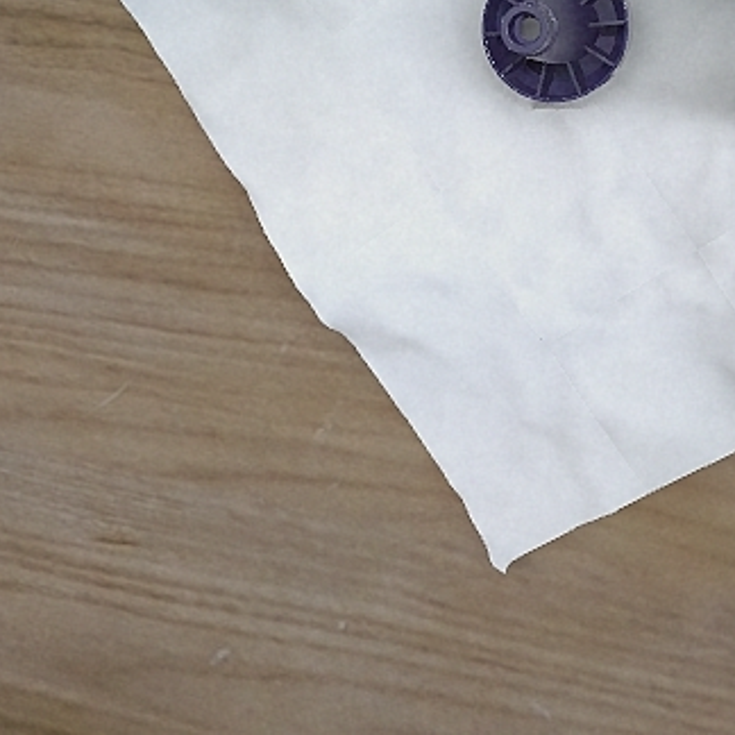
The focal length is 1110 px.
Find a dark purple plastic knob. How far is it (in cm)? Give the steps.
Position in the image: (575, 46)
Opposite edges: (481, 27), (632, 27)
Size in the image = 632 − 481 = 151 px
Real size ≈ 3.7 cm
Distance from the camera = focal length × real size / size in the image = 1110 × 3.7 / 151 = 27.2 cm
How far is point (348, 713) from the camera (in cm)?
34.0
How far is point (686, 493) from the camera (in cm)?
30.4
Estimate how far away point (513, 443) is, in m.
0.311
